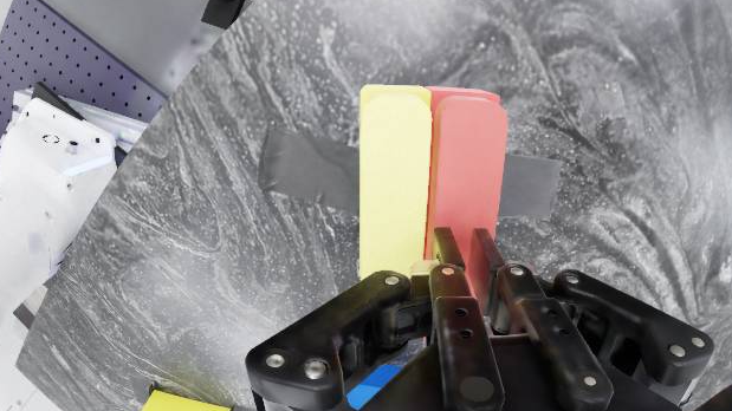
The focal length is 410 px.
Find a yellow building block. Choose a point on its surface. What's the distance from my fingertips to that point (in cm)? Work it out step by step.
Where the fingertips would meet: at (458, 248), depth ≈ 17.4 cm
Yellow building block: at (395, 165), depth ≈ 16.6 cm
Ahead = object depth − fingertip depth = 16.6 − 17.4 = -0.8 cm
Right of the fingertips ≈ -2.8 cm
Down from the fingertips ≈ -3.4 cm
Straight-line distance = √(ahead² + right² + down²) = √((-0.8)² + (-2.8)² + (-3.4)²) = 4.5 cm
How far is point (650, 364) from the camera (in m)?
0.09
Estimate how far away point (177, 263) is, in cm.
32.4
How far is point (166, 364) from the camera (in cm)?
37.4
